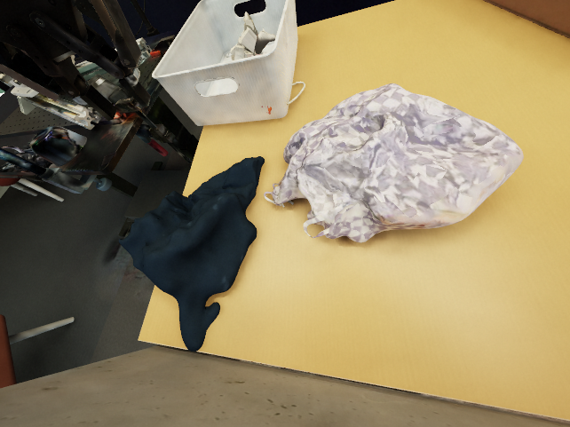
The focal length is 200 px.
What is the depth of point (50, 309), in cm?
127.7
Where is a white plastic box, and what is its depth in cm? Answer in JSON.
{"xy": [215, 22], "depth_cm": 65.5}
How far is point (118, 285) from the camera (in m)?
1.230
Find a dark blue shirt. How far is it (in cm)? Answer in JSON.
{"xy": [202, 244], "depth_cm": 31.8}
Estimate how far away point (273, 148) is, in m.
0.460
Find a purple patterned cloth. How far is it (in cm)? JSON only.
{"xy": [407, 170], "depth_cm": 25.4}
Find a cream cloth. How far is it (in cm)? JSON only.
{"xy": [251, 44], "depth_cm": 51.5}
